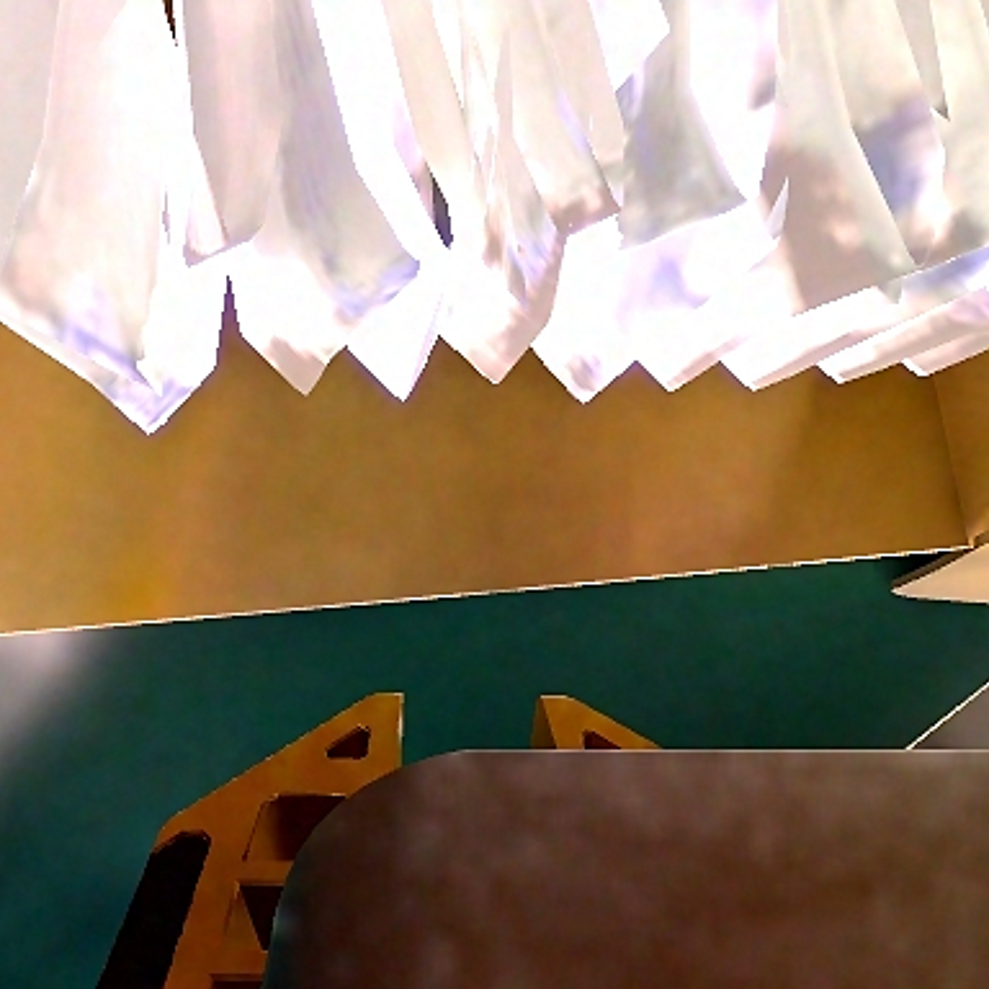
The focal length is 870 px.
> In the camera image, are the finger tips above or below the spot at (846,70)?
below
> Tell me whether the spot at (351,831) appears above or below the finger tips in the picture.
below
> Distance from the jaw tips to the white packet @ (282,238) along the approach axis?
about 72 millimeters
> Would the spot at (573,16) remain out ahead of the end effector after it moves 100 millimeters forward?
no
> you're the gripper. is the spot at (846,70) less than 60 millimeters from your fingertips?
no
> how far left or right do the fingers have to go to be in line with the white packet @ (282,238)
30 millimeters left
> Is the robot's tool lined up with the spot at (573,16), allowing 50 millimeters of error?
no
